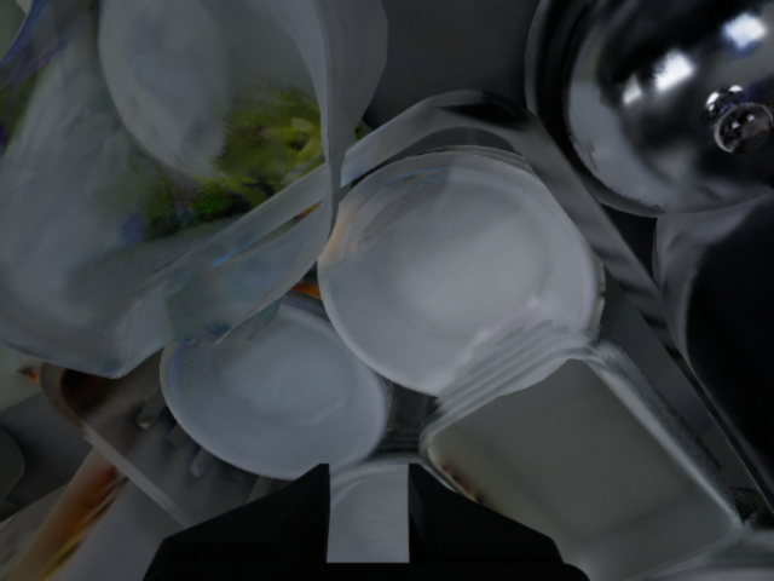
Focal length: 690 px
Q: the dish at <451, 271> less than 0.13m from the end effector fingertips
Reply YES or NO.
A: YES.
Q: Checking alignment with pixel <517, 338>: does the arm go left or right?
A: Right.
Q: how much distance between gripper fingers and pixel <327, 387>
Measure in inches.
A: 2.1in.
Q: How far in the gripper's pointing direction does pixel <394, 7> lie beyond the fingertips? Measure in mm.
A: 27mm.
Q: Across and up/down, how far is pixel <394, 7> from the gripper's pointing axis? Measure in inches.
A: 0.3in to the right and 4.9in up.
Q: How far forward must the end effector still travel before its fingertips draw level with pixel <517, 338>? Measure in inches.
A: 0.7in.
